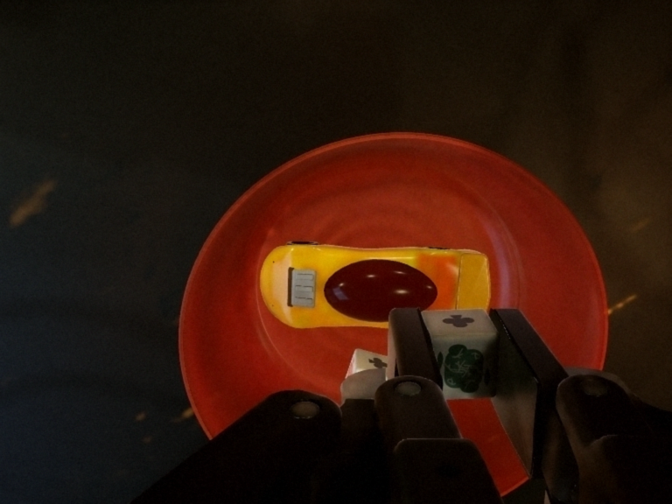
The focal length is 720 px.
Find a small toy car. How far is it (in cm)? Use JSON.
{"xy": [423, 283], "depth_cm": 22.6}
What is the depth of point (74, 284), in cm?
24.4
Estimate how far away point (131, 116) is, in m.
0.23
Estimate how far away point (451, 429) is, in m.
0.11
